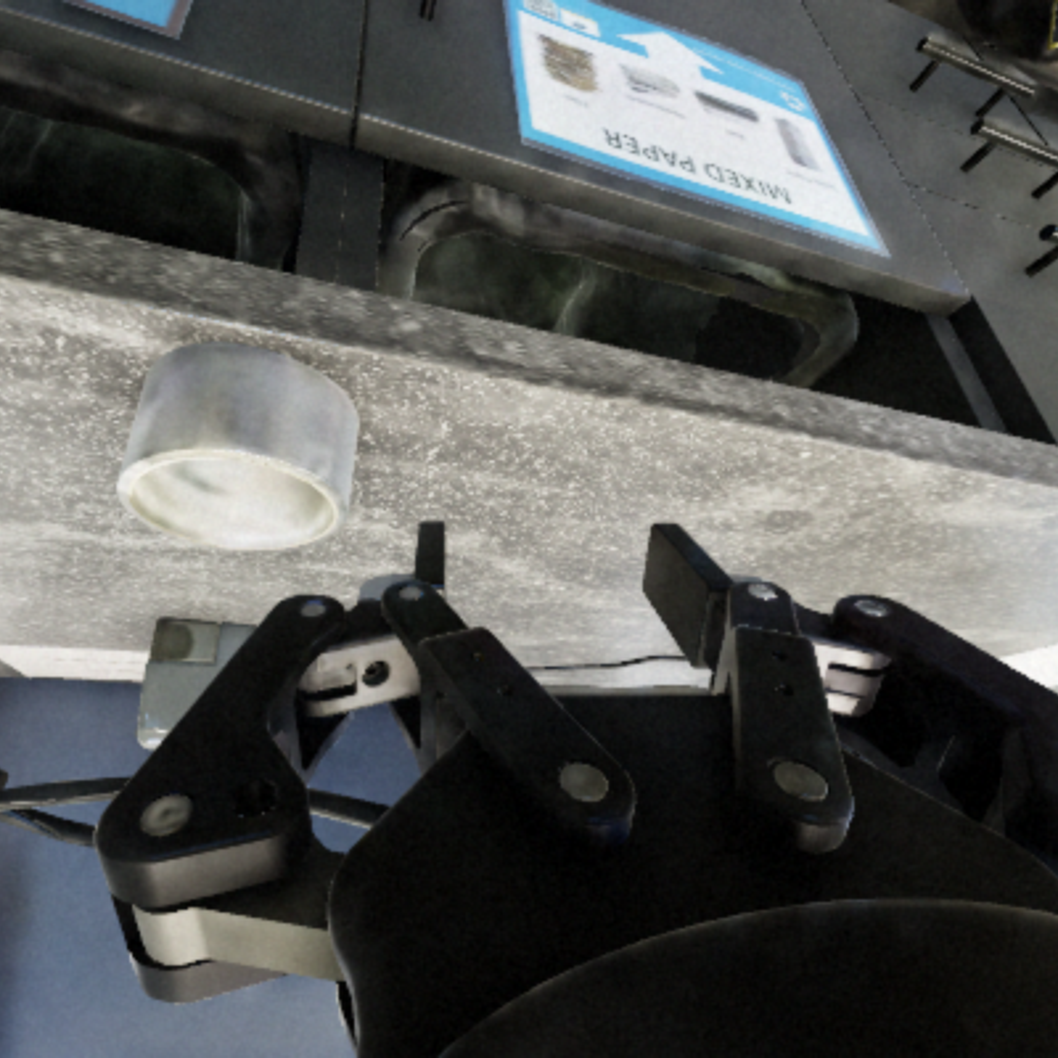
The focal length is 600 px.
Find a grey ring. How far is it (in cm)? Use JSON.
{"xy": [231, 411], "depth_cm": 21.8}
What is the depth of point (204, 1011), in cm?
61.4
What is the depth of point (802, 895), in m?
0.065
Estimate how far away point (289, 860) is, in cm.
7.2
